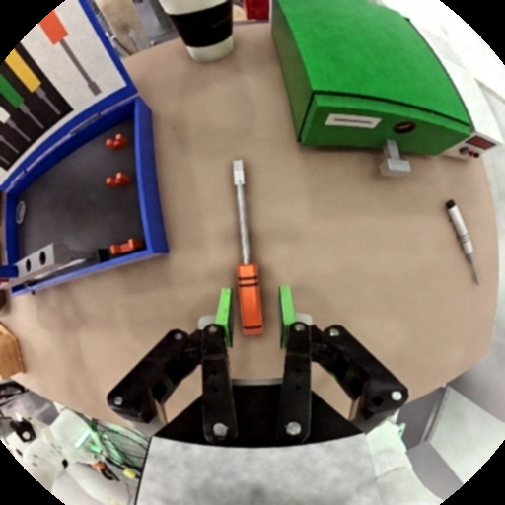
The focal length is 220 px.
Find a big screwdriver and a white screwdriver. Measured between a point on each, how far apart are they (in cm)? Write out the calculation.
Big screwdriver: pixel (251, 317), depth ≈ 18.9 cm
White screwdriver: pixel (460, 222), depth ≈ 17.9 cm
Difference in the image plane ≈ 27.7 cm
Depth difference = 18.9 − 17.9 = 1.0 cm
Straight-line distance = √(difference in the image plane² + depth difference²) = √(27.7² + 1.0²) = 27.7 cm
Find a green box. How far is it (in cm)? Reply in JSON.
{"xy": [332, 61], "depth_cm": 11.5}
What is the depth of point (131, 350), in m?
0.21
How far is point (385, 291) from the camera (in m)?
0.20
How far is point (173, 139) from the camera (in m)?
0.21
